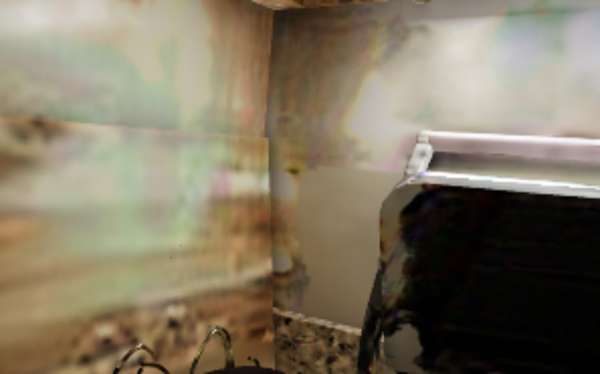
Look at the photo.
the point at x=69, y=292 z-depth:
0.48 metres
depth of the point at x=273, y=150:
0.79 metres
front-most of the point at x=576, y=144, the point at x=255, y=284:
The point at x=576, y=144
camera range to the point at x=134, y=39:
0.58 metres
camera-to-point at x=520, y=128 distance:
0.65 metres
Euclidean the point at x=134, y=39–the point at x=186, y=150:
0.12 metres
